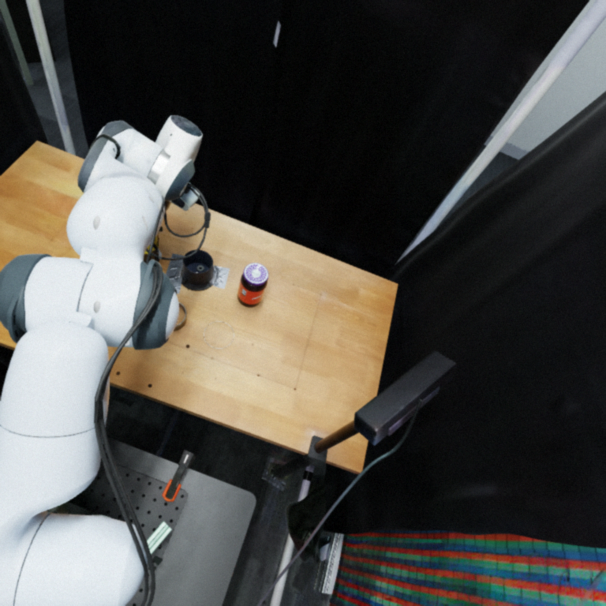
The camera sees the dark jar at (244, 295) at a depth of 109.6 centimetres.
Pixel (499, 430) is at a depth of 79.3 centimetres.
Measured from the camera, pixel (334, 149) is 129.5 centimetres away.
In camera coordinates, the black cylindrical holder at (205, 259) has a depth of 115.4 centimetres.
Pixel (503, 252) appears at a camera distance of 91.2 centimetres.
In this image, the depth of pixel (573, 594) is roughly 64.8 centimetres.
